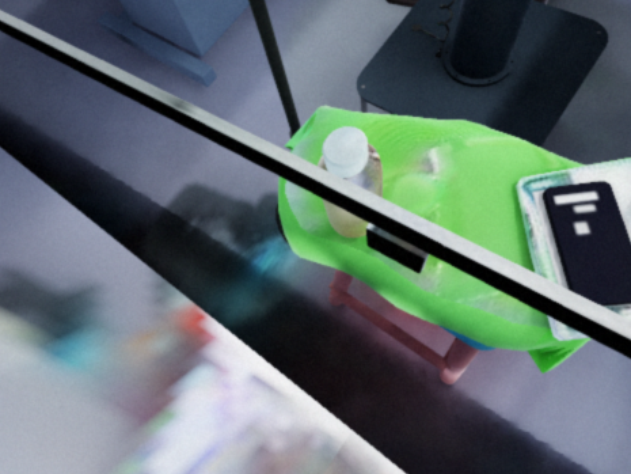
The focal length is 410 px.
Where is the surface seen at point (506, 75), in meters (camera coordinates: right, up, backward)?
(0.519, 0.437, -1.132)

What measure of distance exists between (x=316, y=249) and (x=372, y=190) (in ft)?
0.60

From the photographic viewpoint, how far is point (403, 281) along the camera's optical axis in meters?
0.56

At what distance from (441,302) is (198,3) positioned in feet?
4.56

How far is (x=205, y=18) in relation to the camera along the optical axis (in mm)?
1490

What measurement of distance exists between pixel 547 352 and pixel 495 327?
14.5 cm

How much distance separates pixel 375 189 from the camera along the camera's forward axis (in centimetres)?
45.8

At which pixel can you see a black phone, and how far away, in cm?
(601, 266), 48.9 cm

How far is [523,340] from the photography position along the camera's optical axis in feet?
1.73

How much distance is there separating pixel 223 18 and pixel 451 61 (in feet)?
2.95

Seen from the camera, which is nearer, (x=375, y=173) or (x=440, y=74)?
(x=375, y=173)

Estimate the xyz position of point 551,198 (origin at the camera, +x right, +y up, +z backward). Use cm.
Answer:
(29.6, 4.8, -52.5)

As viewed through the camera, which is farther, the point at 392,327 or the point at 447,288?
the point at 392,327

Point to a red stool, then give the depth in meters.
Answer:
[453,357], 0.904 meters

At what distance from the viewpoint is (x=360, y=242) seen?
58.3 cm

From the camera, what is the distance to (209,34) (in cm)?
154.5

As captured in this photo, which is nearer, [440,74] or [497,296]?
[497,296]

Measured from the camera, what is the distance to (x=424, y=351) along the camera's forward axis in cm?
99.0

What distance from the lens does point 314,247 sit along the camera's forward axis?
2.015ft
